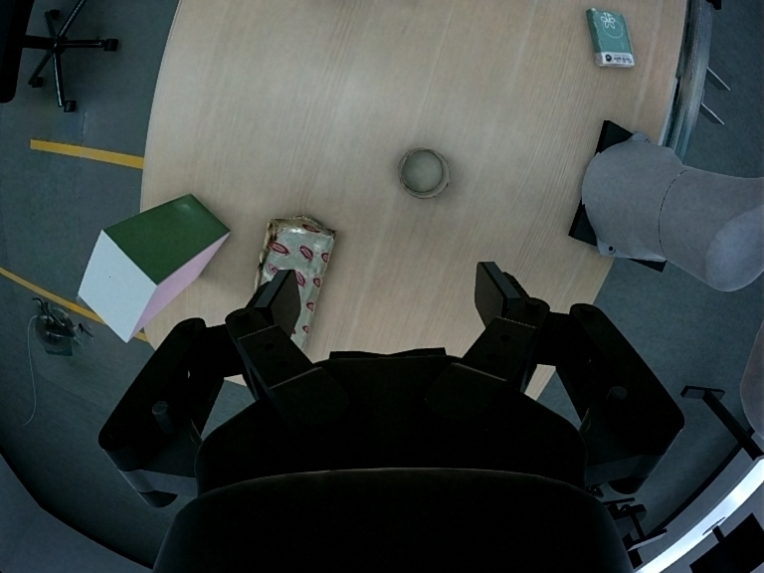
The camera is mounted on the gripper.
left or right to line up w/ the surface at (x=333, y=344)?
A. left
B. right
A
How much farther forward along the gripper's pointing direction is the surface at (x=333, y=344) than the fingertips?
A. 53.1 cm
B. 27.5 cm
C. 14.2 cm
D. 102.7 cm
B
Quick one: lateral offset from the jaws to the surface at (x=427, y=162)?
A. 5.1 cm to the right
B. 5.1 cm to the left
A
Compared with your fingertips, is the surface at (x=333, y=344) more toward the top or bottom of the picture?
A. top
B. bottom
B
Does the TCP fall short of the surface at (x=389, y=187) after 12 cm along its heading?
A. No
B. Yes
B
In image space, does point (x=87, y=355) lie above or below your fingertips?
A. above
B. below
B
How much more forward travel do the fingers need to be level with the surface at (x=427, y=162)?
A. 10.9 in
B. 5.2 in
A
